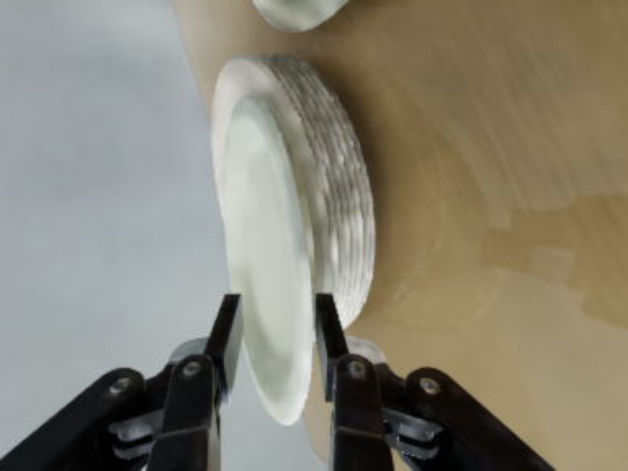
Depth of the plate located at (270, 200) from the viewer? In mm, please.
About 196 millimetres

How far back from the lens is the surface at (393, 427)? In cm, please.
About 8.2 centimetres

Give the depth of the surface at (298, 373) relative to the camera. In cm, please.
About 12.8 centimetres

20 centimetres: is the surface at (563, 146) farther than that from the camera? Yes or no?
No

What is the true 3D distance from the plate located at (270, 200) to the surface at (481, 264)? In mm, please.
About 127 millimetres

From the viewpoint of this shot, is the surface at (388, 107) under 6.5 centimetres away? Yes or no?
No

